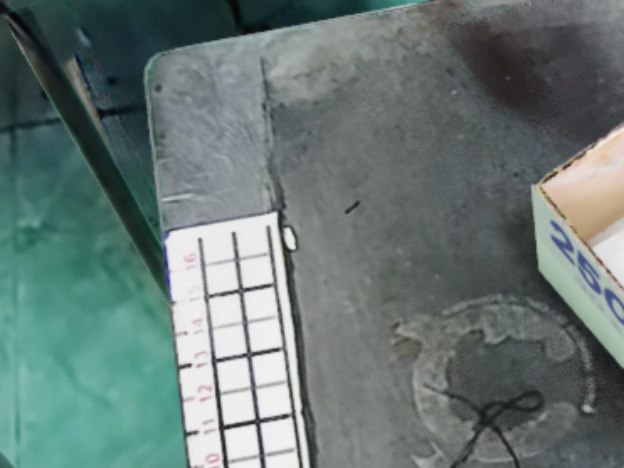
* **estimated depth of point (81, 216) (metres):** 1.47
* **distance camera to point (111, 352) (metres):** 1.40
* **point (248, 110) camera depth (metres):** 0.50
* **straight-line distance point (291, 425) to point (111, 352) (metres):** 0.97
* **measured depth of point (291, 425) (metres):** 0.45
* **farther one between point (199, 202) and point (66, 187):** point (66, 187)
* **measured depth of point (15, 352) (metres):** 1.42
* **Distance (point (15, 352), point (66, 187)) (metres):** 0.16
